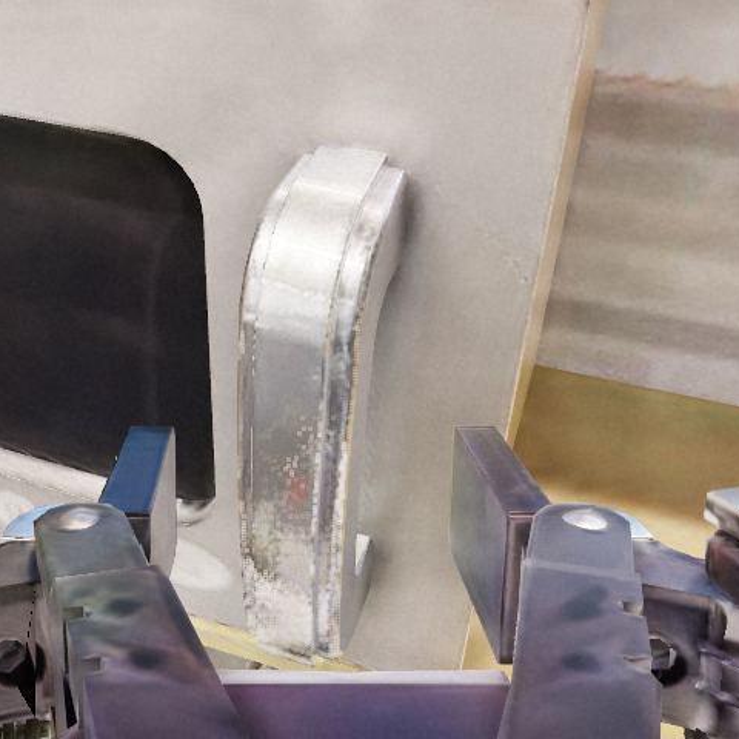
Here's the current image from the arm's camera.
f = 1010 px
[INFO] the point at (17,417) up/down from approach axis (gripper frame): 1.8 cm down.
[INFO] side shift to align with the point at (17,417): 6.8 cm left.
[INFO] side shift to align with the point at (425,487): 2.4 cm right.
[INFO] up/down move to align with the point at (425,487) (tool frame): 1.6 cm down.
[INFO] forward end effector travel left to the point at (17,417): 7.8 cm.
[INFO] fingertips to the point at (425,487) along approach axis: 3.0 cm.
